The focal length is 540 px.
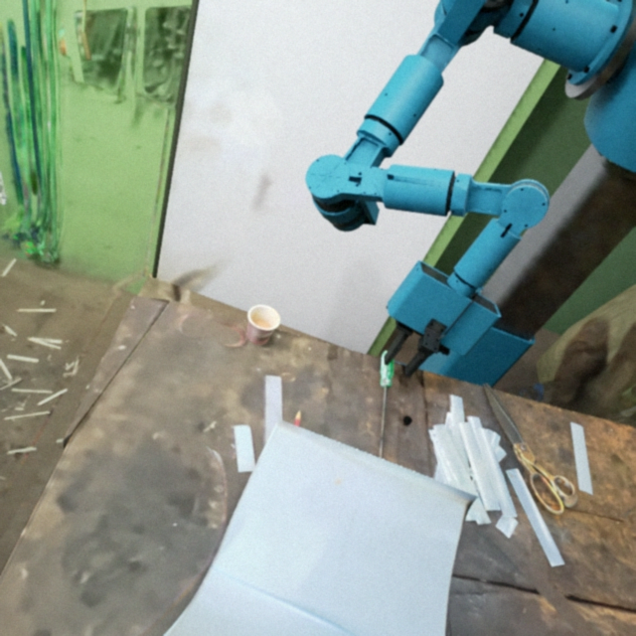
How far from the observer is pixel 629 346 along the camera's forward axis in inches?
85.32

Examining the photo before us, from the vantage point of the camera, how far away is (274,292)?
6.822 feet

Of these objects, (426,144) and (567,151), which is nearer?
(426,144)

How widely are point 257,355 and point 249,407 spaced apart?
0.323ft

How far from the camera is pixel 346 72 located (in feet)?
4.83

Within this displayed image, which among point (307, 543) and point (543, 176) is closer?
point (307, 543)

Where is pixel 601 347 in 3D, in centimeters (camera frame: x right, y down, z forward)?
(117.4, 12.1, 222.5)

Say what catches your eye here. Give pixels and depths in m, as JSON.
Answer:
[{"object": "small white strip", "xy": [241, 439], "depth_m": 0.731}, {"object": "scissors", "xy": [522, 452], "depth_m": 0.859}, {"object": "green handled screwdriver", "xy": [386, 374], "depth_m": 0.879}]

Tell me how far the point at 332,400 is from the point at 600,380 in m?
1.83

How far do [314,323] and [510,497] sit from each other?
140.5 cm

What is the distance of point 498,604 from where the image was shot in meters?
0.69

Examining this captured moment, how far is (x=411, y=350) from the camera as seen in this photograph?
2.33 meters

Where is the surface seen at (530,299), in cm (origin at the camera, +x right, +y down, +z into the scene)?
(45.6, -3.9, 115.4)

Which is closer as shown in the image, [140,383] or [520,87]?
[140,383]

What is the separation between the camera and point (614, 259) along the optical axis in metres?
2.39

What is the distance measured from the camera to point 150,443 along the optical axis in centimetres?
69.0

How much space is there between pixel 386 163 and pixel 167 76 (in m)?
0.69

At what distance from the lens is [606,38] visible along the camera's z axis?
2.676ft
